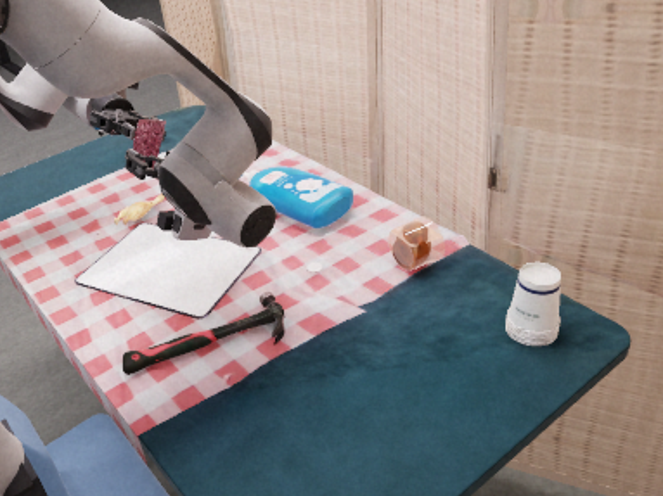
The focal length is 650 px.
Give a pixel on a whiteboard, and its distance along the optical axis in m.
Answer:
(167, 275), 1.221 m

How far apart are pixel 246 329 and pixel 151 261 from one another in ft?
0.992

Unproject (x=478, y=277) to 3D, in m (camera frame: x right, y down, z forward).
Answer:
(0.255, 0.051, 1.176)

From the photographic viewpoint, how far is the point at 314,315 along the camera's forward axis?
111.3 centimetres

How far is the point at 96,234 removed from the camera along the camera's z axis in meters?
1.366

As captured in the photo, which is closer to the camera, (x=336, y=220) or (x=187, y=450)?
(x=187, y=450)

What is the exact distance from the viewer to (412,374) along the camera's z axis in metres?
0.994

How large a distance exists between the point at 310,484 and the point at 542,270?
0.468m

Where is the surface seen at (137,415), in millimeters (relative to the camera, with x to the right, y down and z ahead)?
(-289, 251, 946)

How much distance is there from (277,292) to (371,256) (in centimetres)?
19.7

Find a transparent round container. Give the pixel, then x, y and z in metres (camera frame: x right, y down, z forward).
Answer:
(409, 256), at (0.135, 0.015, 1.169)

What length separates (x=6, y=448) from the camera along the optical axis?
0.852 meters

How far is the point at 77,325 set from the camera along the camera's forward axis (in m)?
1.120

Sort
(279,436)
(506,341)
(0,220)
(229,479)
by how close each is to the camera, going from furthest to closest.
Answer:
1. (0,220)
2. (506,341)
3. (279,436)
4. (229,479)

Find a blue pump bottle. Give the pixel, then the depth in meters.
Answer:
(291,185), 1.356 meters

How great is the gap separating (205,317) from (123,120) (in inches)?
15.12

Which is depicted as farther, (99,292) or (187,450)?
(99,292)

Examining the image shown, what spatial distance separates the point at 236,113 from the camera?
86.4 centimetres

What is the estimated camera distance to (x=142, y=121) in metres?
1.109

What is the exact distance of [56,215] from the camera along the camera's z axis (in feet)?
4.736
